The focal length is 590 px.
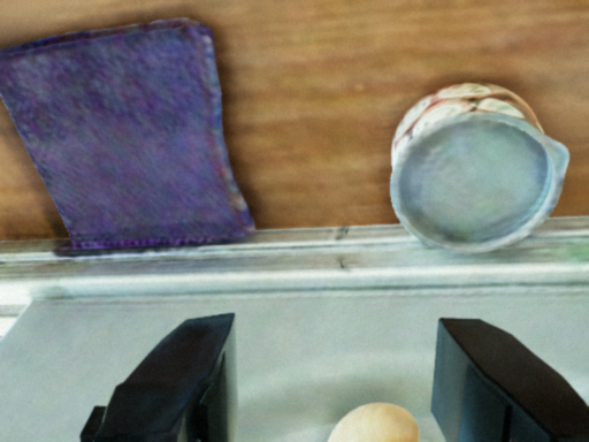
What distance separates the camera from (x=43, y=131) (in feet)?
0.90

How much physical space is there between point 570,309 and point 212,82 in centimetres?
17.3

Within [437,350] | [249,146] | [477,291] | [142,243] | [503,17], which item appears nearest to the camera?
[437,350]

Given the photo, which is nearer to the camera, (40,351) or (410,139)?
(410,139)

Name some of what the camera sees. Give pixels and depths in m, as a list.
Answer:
- dark purple towel [157, 124]: 0.264 m

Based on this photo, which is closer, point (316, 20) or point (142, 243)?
point (316, 20)

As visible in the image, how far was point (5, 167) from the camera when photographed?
304 mm

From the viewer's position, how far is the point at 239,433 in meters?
0.23

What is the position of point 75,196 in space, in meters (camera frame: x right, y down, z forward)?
(-0.109, -0.012, 0.293)

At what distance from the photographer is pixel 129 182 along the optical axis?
284 mm

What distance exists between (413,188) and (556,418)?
0.16m

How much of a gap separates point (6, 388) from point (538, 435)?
0.23 meters

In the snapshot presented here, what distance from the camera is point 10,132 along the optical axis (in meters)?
0.29

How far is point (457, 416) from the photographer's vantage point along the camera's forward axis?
0.12 meters

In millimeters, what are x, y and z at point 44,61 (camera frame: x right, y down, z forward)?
(-108, -69, 254)

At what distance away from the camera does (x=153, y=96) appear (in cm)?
25.6

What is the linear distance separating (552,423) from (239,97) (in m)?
0.20

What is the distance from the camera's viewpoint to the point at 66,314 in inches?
11.10
